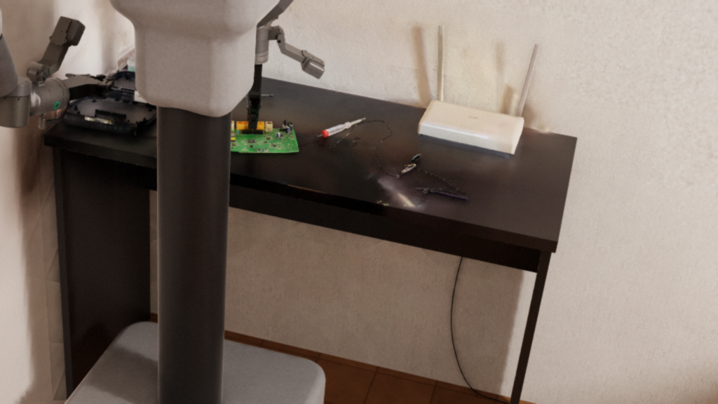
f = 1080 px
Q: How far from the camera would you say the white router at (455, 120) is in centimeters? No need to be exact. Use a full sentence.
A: The scene depth at the white router at (455, 120) is 225 cm.
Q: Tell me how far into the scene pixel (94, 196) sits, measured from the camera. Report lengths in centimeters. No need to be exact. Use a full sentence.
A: The distance between the lens and pixel (94, 196) is 235 cm.
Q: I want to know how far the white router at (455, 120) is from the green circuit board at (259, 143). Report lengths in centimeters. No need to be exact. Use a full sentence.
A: Taking depth into account, the white router at (455, 120) and the green circuit board at (259, 143) are 42 cm apart.
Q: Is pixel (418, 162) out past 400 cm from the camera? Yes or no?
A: no
